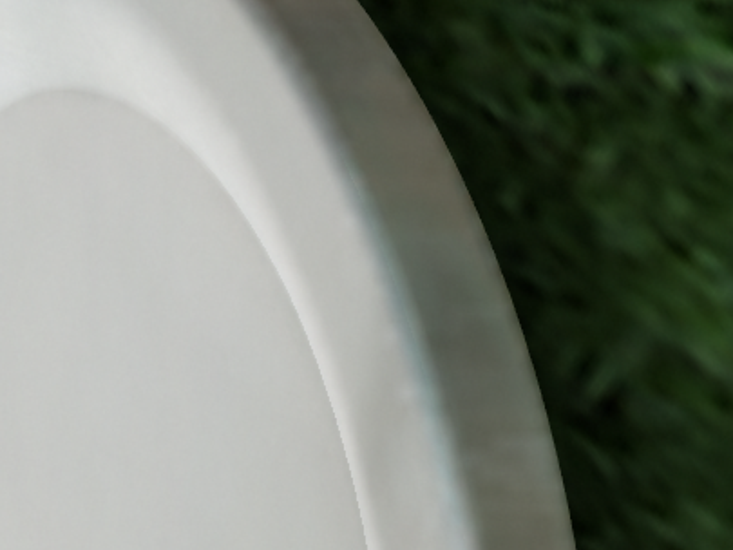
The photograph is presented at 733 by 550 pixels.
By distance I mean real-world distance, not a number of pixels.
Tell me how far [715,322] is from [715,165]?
20mm

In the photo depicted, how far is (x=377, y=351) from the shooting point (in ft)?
0.747

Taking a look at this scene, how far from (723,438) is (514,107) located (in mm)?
57

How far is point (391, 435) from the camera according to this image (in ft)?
0.744

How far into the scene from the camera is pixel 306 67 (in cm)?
23.8

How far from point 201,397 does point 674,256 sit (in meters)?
0.085

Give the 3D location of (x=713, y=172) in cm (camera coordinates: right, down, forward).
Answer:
(4.3, -1.3, 23.4)

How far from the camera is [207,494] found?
0.293 m

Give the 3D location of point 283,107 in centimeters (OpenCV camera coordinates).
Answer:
(-1.0, -2.1, 23.9)

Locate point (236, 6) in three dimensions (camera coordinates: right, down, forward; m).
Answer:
(-0.017, -0.035, 0.246)

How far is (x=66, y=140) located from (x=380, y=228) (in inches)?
4.19

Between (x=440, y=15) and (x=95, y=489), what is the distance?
106 millimetres

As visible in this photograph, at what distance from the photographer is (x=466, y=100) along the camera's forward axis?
0.271 m

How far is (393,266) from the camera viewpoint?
226 mm

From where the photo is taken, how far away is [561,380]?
260 mm

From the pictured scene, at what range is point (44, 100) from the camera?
0.324 m

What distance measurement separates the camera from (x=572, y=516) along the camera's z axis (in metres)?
0.260
